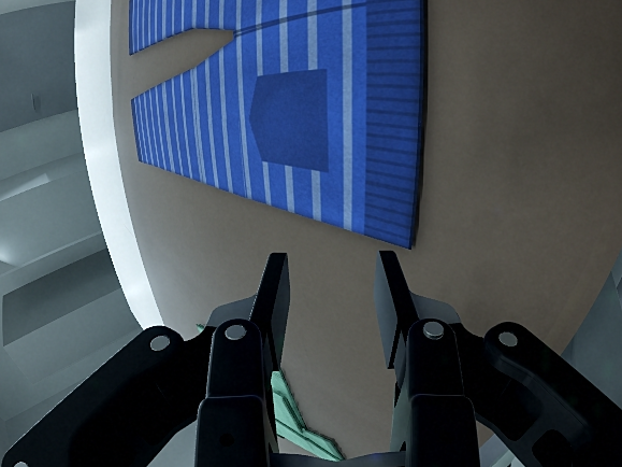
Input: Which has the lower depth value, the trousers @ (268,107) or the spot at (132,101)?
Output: The trousers @ (268,107), I think.
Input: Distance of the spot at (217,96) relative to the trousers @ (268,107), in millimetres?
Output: They're about 71 millimetres apart.
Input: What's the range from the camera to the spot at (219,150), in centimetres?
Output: The depth is 27.2 centimetres.
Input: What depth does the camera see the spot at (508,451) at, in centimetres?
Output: Its depth is about 30.8 centimetres.
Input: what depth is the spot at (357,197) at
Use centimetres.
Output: I'd estimate 18.5 centimetres.
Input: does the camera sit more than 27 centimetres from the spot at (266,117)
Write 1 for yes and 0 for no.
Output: 0
